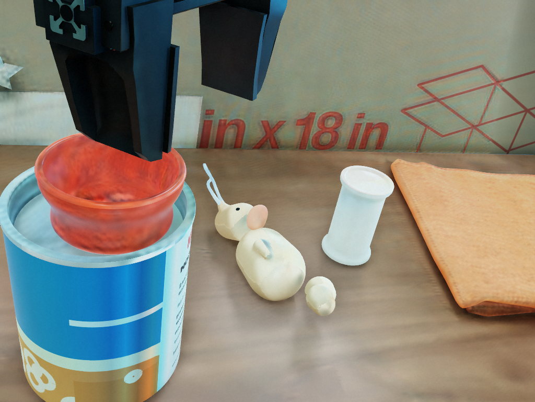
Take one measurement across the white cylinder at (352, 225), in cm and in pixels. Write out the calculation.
Actual size ~ 5.6 cm
Edge pixels: (340, 263), (371, 168)
Size in the image = sqrt((371 - 340)**2 + (263 - 168)**2) = 100 px
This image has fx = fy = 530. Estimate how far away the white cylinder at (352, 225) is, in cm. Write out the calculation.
Depth = focal length * actual size / size in the image = 530 * 5.6 / 100 = 29.7 cm
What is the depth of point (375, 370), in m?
0.241
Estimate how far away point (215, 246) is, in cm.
29.6
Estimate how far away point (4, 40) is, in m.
0.314
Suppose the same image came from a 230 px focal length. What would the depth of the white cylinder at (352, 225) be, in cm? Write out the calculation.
Depth = focal length * actual size / size in the image = 230 * 5.6 / 100 = 12.9 cm
